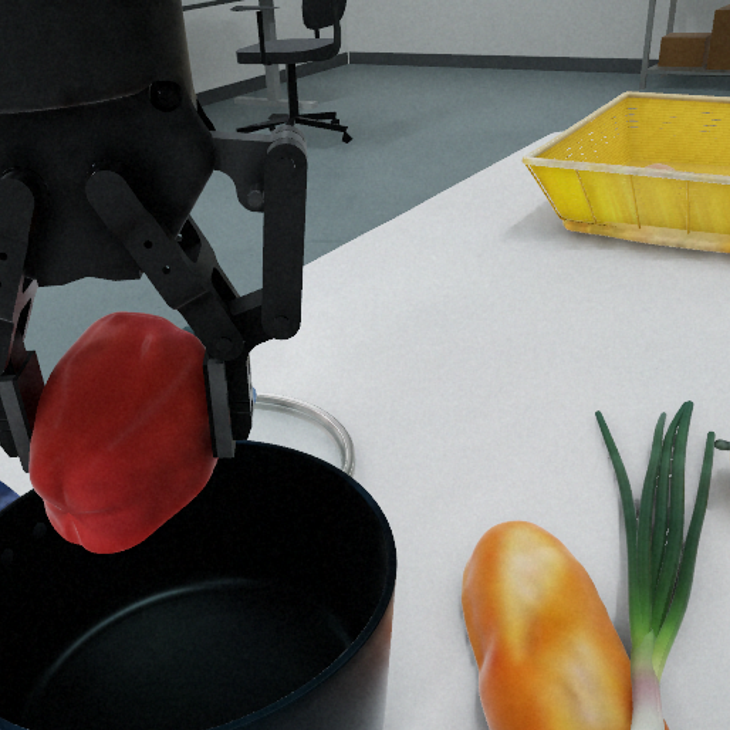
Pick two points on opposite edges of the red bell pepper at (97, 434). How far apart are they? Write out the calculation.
Physical size ~ 5.6 cm
Edge pixels: (31, 442), (208, 421)
Apparent size = sqrt((208 - 31)**2 + (442 - 421)**2) = 178 px
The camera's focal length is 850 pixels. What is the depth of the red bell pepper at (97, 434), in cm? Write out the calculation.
Distance = focal length * physical size / apparent size = 850 * 5.6 / 178 = 26.7 cm
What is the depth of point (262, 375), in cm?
63.1
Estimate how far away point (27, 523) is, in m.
0.370
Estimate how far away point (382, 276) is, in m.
0.785
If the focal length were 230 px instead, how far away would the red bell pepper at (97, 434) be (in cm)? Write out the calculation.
Distance = focal length * physical size / apparent size = 230 * 5.6 / 178 = 7.2 cm
